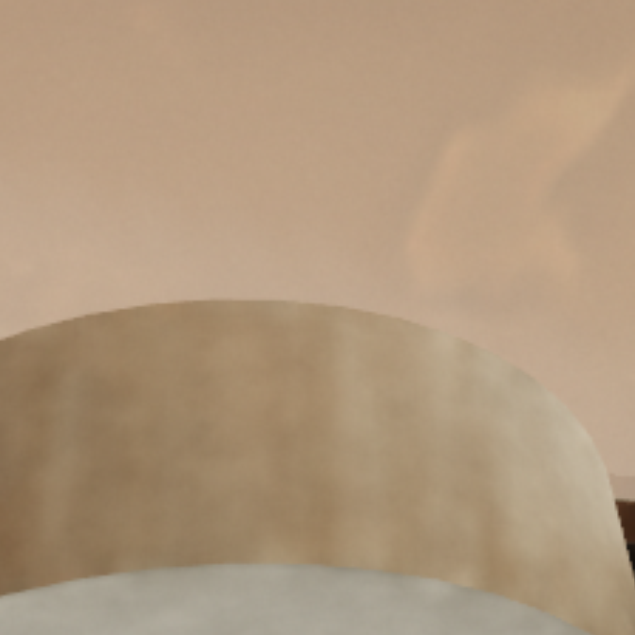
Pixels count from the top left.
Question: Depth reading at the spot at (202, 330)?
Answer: Approximately 90 millimetres

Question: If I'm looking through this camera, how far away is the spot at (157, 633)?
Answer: Approximately 83 millimetres

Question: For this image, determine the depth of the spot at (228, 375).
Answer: Approximately 88 millimetres

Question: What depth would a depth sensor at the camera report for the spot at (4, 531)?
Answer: Approximately 83 millimetres

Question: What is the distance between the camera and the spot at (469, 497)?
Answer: Approximately 87 millimetres

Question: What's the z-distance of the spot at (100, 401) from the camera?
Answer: Approximately 87 millimetres

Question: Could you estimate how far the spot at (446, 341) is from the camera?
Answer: Approximately 95 millimetres

